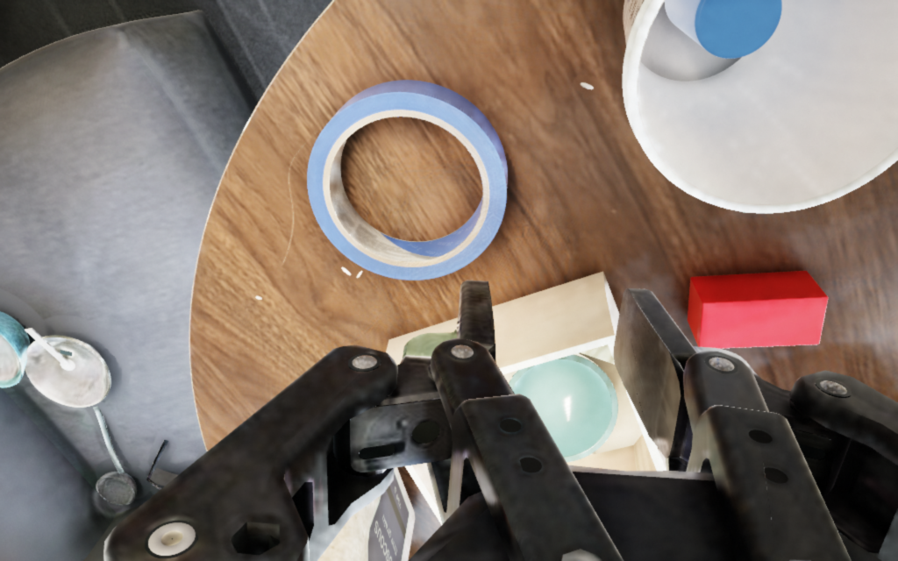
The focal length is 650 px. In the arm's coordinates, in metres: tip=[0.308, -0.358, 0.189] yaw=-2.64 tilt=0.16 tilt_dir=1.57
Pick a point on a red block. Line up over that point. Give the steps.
Red block: at (797, 302)
Spot straight below the gripper: (536, 125)
Gap right in the image: about 0.137 m
Gap up in the image: about -0.070 m
Image right, in the arm's axes = (cos(yaw), sin(yaw)) = (cos(-2.64), sin(-2.64)) = (-0.877, -0.481)
Image up, in the arm's axes = (-sin(yaw), cos(yaw)) = (0.481, -0.877)
Move = gap right * image right + gap up * image up = 0.137 * (-0.877, -0.481) + (-0.070) * (0.481, -0.877) = (-0.154, -0.005) m
Target = tip + move = (0.308, -0.358) + (-0.154, -0.005) = (0.154, -0.363) m
Length of the move = sqrt((-0.154)^2 + (-0.005)^2) = 0.154 m
Lined up to begin with (within 0.02 m)? 0.154 >= 0.02, so no
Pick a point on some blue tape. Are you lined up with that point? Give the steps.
Blue tape: at (489, 213)
Spot straight below the gripper: (536, 125)
Gap right in the image: about -0.019 m
Gap up in the image: about -0.039 m
Image right, in the arm's axes = (cos(yaw), sin(yaw)) = (cos(-2.64), sin(-2.64)) = (-0.877, -0.481)
Image up, in the arm's axes = (-sin(yaw), cos(yaw)) = (0.481, -0.877)
Move = gap right * image right + gap up * image up = -0.019 * (-0.877, -0.481) + (-0.039) * (0.481, -0.877) = (-0.002, 0.043) m
Target = tip + move = (0.308, -0.358) + (-0.002, 0.043) = (0.306, -0.315) m
Length of the move = sqrt((-0.002)^2 + 0.043^2) = 0.043 m
Lined up (within 0.02 m)? 0.043 >= 0.02, so no
